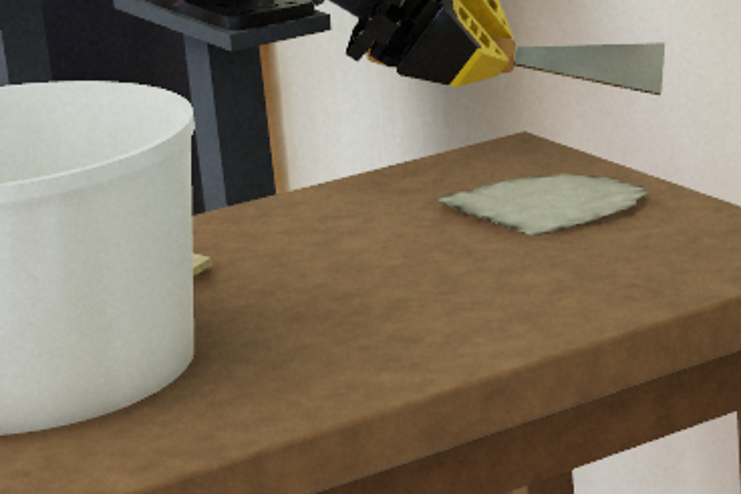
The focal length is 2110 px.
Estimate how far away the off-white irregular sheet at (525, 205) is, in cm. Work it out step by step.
Physical span ≈ 11.9 cm
Edges: (445, 205), (634, 205)
Span in pixels = 634 − 445 = 189 px
Distance = focal length × physical span ÷ span in pixels = 2110 × 11.9 ÷ 189 = 132.9 cm
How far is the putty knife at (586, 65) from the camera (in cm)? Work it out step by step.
Physical span ≈ 10.4 cm
Edges: (507, 63), (662, 68)
Span in pixels = √((662 − 507)² + (68 − 63)²) = 155 px
Distance = focal length × physical span ÷ span in pixels = 2110 × 10.4 ÷ 155 = 141.6 cm
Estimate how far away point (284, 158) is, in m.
2.552
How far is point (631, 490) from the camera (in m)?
2.017
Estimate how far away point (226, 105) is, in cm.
158.5
